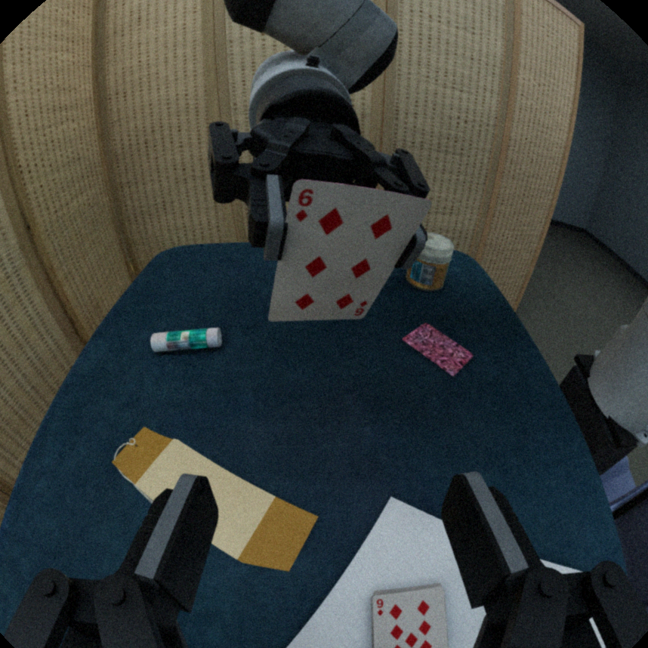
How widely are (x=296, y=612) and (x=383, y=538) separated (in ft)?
0.32

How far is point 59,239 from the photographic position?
0.56 m

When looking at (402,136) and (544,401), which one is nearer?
(544,401)

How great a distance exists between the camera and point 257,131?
154 millimetres

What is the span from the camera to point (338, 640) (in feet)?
0.44

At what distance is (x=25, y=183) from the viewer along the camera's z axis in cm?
39.3

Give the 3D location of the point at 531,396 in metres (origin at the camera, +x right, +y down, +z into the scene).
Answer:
(0.266, 0.090, 0.315)

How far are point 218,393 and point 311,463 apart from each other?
5.31 inches

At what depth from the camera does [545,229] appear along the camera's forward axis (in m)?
1.18

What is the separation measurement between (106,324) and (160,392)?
21.4cm

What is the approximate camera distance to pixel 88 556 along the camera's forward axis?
15.9 cm

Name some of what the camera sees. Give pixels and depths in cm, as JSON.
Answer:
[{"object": "tan strip", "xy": [273, 538], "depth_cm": 20.4}, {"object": "playing card", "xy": [331, 227], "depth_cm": 11.5}]

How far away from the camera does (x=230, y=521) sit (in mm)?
212

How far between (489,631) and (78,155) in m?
1.15

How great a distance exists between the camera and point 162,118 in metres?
0.73

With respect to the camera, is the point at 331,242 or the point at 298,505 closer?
the point at 331,242

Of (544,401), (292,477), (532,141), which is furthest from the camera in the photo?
(532,141)

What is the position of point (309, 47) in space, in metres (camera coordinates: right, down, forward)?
(-0.014, -0.262, 0.200)
